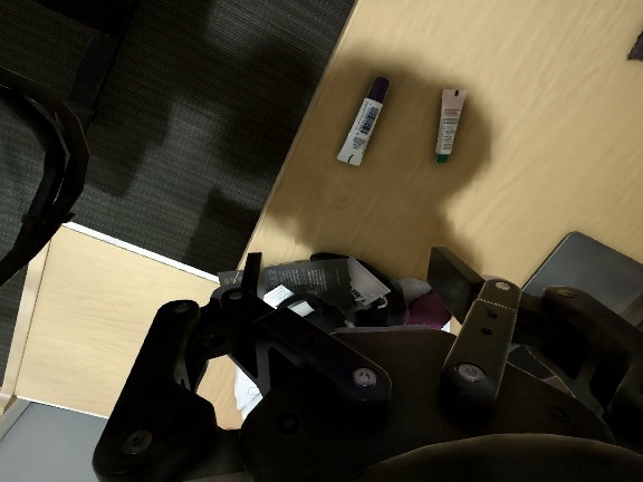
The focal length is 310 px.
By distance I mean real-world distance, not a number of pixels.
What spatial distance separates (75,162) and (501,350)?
0.117m

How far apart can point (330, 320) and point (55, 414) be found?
1513 millimetres

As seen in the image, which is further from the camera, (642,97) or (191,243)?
(191,243)

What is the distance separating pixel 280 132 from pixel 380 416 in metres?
1.044

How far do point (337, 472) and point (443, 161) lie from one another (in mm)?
328

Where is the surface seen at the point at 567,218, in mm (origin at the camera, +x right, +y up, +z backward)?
(296, 28, -404)

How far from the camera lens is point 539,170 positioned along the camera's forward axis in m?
0.372

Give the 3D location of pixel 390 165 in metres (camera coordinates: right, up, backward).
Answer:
(0.072, 0.082, -0.341)

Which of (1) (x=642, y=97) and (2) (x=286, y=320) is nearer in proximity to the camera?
(2) (x=286, y=320)

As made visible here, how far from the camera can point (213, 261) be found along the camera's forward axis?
3.813 ft

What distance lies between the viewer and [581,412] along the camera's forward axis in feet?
0.248

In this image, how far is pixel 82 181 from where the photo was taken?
73 mm

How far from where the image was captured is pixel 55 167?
0.226 feet

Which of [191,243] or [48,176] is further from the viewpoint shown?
[191,243]

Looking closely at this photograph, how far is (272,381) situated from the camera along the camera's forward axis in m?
0.098

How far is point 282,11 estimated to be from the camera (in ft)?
2.931

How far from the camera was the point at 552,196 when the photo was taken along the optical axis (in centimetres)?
38.9
